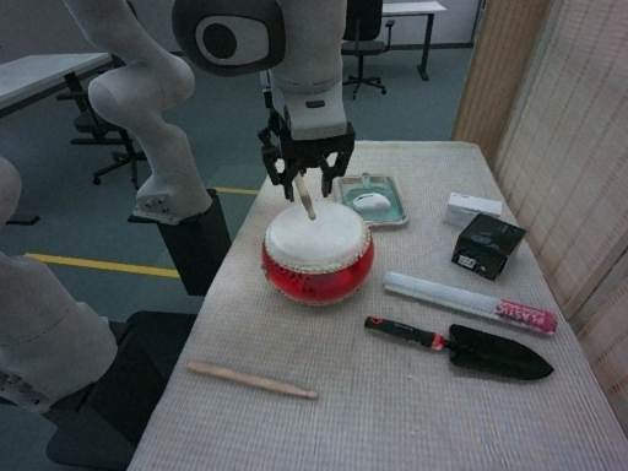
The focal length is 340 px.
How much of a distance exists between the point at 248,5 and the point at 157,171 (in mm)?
662

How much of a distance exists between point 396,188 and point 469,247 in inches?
12.78

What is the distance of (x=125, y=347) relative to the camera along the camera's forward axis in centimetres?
65.1

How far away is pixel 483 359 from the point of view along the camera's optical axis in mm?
584

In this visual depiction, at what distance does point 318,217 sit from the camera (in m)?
0.710

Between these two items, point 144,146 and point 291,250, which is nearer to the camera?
point 291,250

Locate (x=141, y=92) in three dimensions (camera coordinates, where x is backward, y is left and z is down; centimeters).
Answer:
(-72.4, 37.2, -30.9)

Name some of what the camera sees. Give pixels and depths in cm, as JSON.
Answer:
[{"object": "black box", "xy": [493, 255], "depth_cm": 68.7}, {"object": "silver metal tray", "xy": [382, 178], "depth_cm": 104.7}, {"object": "wooden drumstick", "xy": [299, 188], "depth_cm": 59.9}, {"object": "red drum", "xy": [308, 248], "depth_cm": 63.8}]

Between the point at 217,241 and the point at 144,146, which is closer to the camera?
the point at 144,146

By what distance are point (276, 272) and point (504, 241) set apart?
1.573ft

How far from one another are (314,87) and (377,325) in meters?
0.429

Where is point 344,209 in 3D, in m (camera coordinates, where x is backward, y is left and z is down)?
(-0.729, -0.065, -0.057)

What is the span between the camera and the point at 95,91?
687 mm

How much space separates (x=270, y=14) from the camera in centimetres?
31.4

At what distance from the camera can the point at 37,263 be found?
1.629 ft

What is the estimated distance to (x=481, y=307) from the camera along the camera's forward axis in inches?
24.99

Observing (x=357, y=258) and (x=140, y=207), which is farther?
(x=140, y=207)

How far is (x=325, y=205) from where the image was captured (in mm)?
743
